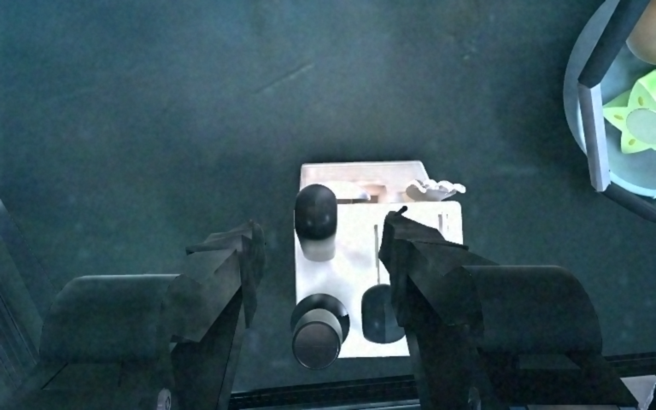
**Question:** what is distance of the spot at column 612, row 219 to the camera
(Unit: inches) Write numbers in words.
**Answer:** Thirteen inches.

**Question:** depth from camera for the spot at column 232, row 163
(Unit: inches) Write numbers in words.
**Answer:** Twelve inches.

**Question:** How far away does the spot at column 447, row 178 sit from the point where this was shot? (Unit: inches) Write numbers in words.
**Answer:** Twelve inches.

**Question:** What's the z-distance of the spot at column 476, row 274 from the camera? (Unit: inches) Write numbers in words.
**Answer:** Three inches.

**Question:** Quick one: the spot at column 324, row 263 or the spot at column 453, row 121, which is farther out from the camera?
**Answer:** The spot at column 453, row 121.

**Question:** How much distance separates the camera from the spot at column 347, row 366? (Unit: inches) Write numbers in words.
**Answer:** Fifteen inches.

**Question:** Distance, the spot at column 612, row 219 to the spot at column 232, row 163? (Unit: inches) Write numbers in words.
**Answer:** Ten inches.

